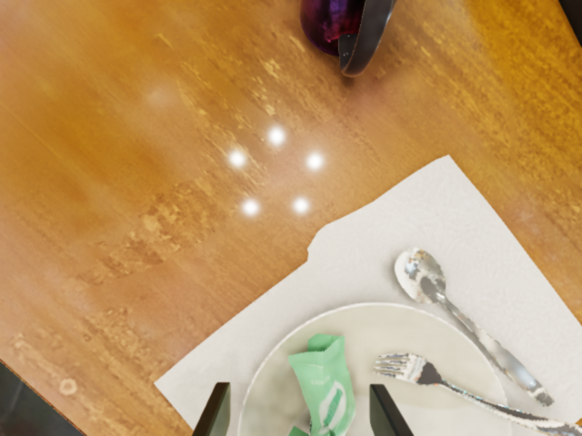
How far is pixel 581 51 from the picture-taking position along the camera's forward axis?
7.77 inches

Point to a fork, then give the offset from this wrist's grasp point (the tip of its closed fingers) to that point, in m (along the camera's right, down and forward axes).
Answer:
[423, 377], offset (0.111, 0.044, 0.064)

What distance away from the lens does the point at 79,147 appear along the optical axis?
0.618ft

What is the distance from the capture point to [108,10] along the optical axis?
7.44 inches

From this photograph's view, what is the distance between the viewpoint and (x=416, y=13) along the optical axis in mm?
194

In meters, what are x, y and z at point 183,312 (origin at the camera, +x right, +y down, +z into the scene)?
(-0.101, 0.089, 0.190)

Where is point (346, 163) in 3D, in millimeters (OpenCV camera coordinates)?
(53, -53, 193)

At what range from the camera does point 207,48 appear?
19.1cm

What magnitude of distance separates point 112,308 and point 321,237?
0.677 ft

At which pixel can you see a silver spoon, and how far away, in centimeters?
[421, 283], 19.0 centimeters

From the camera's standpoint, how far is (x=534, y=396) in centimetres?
19.1

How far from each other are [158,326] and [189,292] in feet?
0.14

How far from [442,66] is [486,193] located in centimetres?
13.0

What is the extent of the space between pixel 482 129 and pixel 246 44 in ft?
0.79

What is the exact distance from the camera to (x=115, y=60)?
189 mm

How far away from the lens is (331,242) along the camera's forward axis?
0.19 metres
